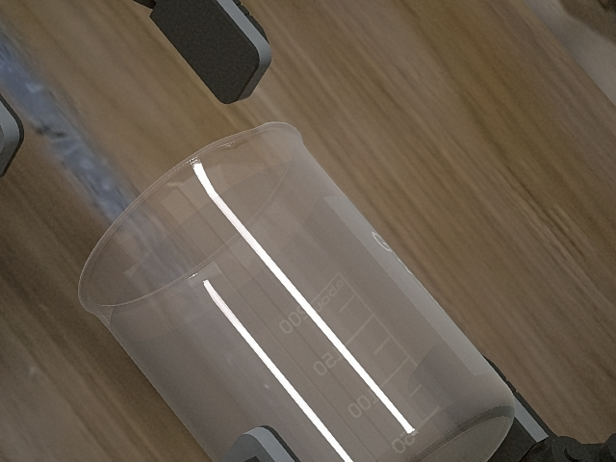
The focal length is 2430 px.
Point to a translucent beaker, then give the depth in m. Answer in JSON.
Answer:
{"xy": [341, 329], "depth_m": 0.585}

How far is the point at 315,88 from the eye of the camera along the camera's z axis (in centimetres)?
98.0

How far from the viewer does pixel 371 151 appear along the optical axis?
0.97 m

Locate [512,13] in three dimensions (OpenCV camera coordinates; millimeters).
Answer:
(90, -96, 1074)

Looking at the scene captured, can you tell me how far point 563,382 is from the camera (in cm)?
93.4

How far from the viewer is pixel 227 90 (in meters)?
0.68

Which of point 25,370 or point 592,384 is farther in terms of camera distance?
point 592,384

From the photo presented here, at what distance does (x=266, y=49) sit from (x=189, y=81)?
279 mm

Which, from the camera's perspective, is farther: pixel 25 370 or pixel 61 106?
pixel 61 106

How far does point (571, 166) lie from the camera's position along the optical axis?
3.355ft

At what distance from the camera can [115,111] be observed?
91.8cm

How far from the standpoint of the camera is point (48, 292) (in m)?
0.84

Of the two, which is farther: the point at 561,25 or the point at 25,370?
the point at 561,25

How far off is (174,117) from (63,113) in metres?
0.05

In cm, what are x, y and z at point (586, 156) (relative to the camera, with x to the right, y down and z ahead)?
(11.8, -3.2, 103.2)

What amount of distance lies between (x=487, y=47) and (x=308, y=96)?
0.11 metres

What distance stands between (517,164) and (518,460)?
15.50 inches

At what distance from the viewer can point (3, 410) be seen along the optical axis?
801 mm
